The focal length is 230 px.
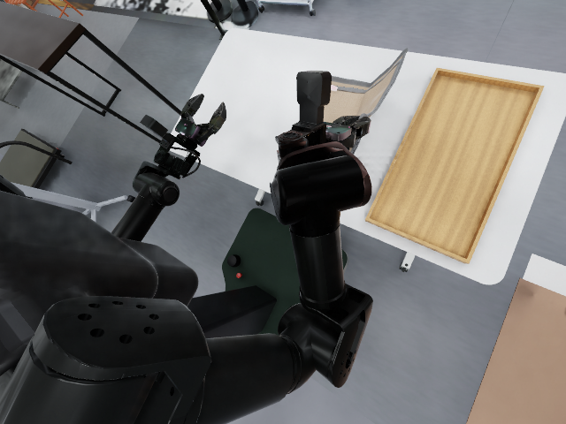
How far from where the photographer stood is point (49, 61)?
1283 mm

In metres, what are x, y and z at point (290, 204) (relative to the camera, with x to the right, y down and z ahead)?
(0.011, -0.009, 0.275)

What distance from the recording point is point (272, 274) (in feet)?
3.846

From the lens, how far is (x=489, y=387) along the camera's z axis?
3.320ft

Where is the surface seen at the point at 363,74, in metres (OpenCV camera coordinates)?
(0.270, -0.459, 0.735)

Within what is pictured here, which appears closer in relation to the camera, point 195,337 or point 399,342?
point 195,337

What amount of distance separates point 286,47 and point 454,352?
161.0cm

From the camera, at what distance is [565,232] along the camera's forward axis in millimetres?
1041

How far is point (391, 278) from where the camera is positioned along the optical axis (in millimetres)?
1261

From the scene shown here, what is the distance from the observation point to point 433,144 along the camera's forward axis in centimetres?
60.8

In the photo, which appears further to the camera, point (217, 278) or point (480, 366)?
point (217, 278)

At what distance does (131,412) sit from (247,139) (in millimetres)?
781

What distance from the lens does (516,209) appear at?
1.703ft

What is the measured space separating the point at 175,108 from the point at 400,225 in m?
2.035

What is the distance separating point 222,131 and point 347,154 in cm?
69.0

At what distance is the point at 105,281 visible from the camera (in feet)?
0.903

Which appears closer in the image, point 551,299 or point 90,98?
point 551,299
